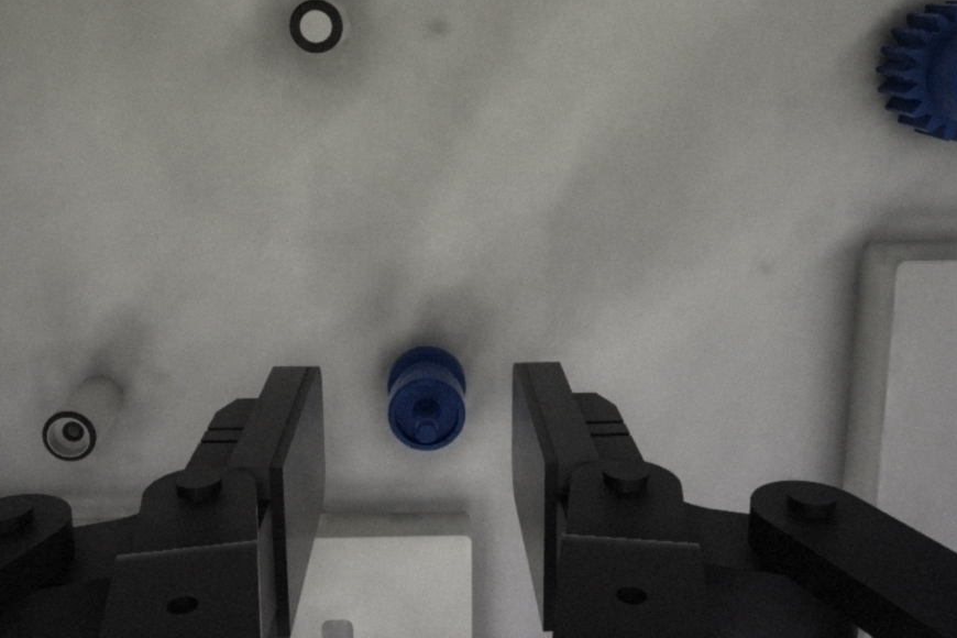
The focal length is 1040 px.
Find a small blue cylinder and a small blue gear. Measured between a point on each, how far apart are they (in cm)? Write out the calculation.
Small blue cylinder: at (427, 392), depth ≈ 16.6 cm
Small blue gear: at (946, 74), depth ≈ 15.3 cm
Difference in the image plane ≈ 9.1 cm
Depth difference = 16.6 − 15.3 = 1.3 cm
Total distance = √(difference in the image plane² + depth difference²) = √(9.1² + 1.3²) = 9.2 cm
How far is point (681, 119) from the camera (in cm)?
17.0
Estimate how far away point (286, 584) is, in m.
0.123
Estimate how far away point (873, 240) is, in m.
0.175
